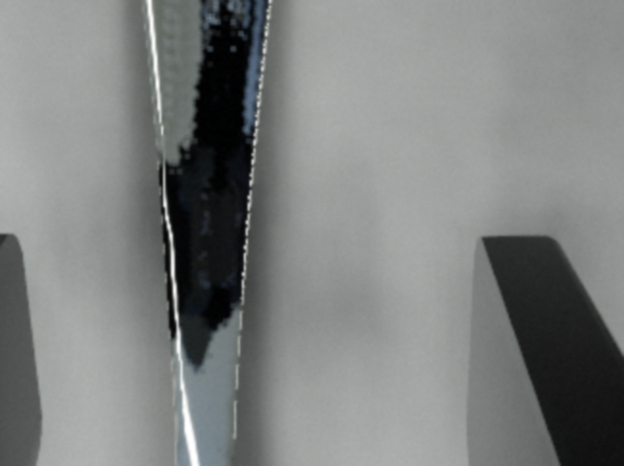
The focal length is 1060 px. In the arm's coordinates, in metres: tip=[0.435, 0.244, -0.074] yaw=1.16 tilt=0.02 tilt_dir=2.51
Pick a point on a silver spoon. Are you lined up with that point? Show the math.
Silver spoon: pixel (204, 173)
Where the gripper would land: (253, 254)
Gap right in the image ≈ -0.003 m
Gap up in the image ≈ 0.010 m
Image right, in the arm's axes = (cos(yaw), sin(yaw)) = (cos(1.16), sin(1.16)) = (0.399, 0.917)
Image up, in the arm's axes = (-sin(yaw), cos(yaw)) = (-0.917, 0.399)
Move = gap right × image right + gap up × image up = -0.003 × (0.399, 0.917) + 0.010 × (-0.917, 0.399) = (-0.010, 0.001) m
New position = tip + move = (0.435, 0.244) + (-0.010, 0.001) = (0.425, 0.245) m
Distance to move = √((-0.010)² + 0.001²) = 0.010 m
Lined up (within 0.02 m)? 0.010 < 0.02, so yes
